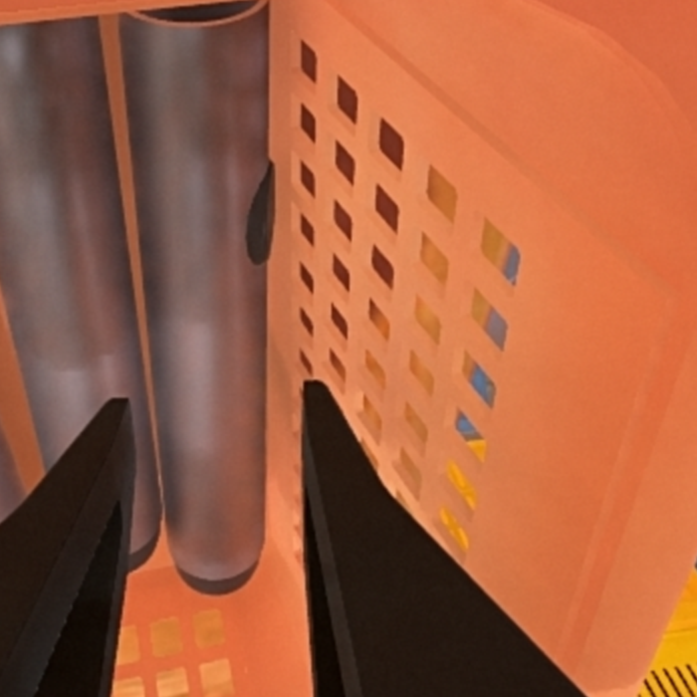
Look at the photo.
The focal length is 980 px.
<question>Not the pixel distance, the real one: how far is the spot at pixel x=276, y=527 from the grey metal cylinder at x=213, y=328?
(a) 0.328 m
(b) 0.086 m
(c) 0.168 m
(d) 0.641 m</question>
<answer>(b) 0.086 m</answer>
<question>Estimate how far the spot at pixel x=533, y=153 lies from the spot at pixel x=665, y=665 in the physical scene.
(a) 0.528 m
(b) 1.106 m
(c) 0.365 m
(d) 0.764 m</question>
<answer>(b) 1.106 m</answer>
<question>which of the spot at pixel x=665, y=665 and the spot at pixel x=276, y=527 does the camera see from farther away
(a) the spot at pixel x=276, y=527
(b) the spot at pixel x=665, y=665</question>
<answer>(b) the spot at pixel x=665, y=665</answer>
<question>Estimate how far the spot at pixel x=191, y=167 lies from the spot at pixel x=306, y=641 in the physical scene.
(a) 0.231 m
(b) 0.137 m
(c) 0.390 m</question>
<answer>(b) 0.137 m</answer>
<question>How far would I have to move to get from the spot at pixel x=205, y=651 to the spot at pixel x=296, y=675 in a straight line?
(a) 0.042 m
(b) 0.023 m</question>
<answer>(b) 0.023 m</answer>
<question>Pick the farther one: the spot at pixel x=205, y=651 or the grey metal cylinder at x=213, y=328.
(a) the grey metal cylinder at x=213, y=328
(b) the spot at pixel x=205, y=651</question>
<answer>(b) the spot at pixel x=205, y=651</answer>
